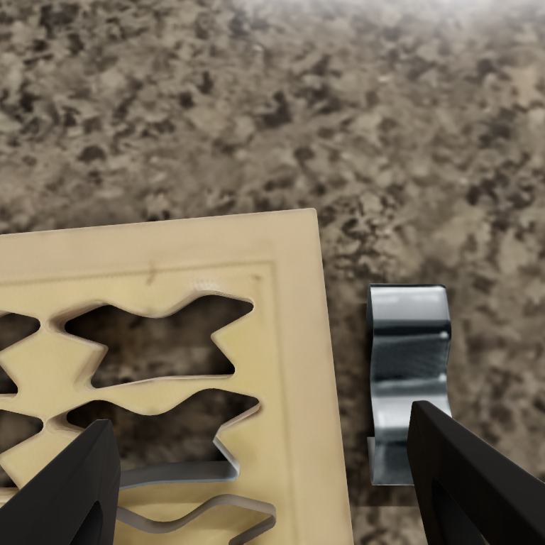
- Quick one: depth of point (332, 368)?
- 159 mm
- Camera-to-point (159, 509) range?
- 153 mm
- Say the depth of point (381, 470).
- 162 mm
